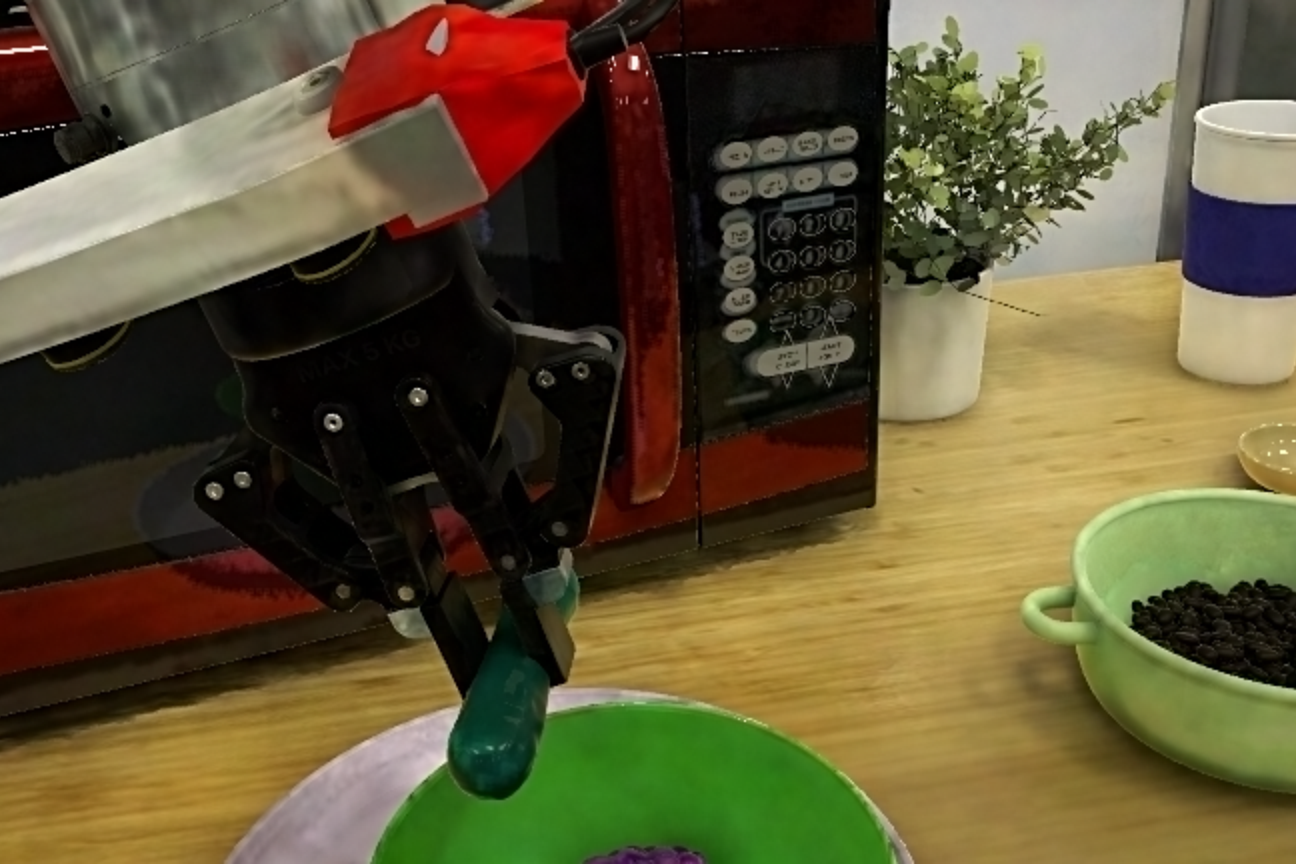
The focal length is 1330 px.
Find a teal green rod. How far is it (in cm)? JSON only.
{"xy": [515, 685], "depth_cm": 38.3}
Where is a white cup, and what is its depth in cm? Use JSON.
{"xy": [1243, 225], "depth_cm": 77.9}
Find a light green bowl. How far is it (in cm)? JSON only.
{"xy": [1137, 689], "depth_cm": 51.7}
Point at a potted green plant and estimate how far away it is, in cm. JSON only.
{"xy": [919, 345], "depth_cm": 77.9}
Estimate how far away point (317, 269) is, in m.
0.280
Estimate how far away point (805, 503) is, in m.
0.662
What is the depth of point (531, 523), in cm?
38.3
